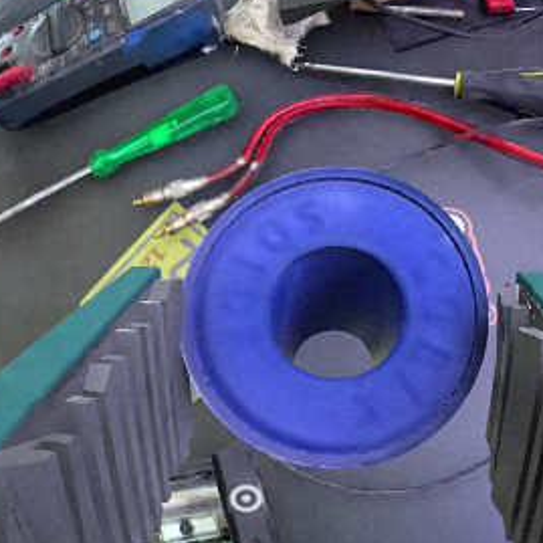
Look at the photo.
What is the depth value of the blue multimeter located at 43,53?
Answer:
Looks like 35.1 cm.
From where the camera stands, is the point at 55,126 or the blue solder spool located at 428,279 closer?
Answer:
It's the blue solder spool located at 428,279.
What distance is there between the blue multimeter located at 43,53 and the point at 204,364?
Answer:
Close to 34.2 cm.
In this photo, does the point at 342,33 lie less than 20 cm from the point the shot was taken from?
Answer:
no
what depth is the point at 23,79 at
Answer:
34.3 cm.
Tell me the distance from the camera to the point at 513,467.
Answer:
Estimated at 5.9 cm.
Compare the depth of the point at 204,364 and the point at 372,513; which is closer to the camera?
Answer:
That's the point at 204,364.
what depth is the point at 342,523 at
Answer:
About 26.7 cm from the camera.
